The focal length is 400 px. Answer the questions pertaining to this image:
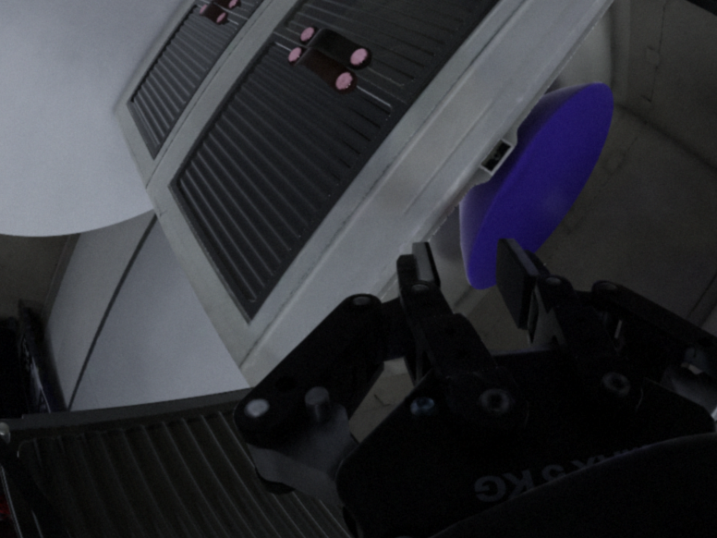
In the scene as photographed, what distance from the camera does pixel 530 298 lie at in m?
0.13

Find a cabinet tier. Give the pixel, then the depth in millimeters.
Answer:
(324, 107), 295 millimeters

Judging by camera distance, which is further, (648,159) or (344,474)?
(648,159)

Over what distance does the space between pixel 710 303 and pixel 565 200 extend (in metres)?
0.22

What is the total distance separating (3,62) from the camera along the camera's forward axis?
14.44 inches

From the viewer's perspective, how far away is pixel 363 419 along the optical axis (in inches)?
13.13

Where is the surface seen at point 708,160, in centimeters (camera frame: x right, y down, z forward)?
(42.2, -12.7, 34.1)

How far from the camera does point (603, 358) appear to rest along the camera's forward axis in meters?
0.07

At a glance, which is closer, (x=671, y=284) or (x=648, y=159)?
(x=671, y=284)

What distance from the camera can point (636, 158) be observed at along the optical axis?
1.311 feet

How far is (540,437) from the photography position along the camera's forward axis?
68mm

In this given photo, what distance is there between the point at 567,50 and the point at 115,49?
62.2 centimetres

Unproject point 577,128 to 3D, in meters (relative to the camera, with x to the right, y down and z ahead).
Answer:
(0.199, -0.127, 0.313)

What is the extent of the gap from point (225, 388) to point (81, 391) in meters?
0.77

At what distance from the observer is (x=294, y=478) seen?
79 millimetres

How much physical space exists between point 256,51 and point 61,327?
1452 millimetres

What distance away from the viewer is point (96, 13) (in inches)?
16.65

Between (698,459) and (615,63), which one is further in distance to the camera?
(615,63)
